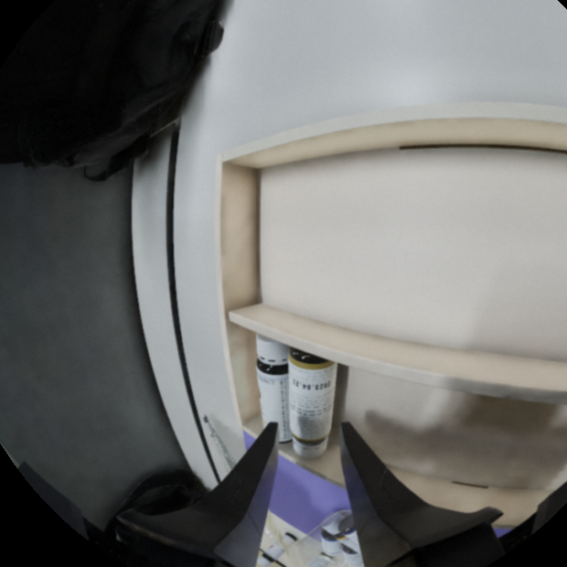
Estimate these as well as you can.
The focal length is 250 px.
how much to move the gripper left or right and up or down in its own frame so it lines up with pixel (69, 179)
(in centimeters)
left: 34.0 cm and up: 16.2 cm
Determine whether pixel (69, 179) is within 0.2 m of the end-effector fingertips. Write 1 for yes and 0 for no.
0
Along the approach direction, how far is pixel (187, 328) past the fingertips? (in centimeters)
12.9 cm
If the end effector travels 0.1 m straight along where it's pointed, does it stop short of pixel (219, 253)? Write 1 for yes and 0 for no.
0
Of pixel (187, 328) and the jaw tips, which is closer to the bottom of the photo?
the jaw tips
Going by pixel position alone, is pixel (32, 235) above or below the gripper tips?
above
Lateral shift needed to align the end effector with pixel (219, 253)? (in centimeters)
left: 4.7 cm
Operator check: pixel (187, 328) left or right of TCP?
left
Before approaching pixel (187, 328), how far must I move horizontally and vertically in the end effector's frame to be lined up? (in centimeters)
left: 12.2 cm and down: 1.8 cm
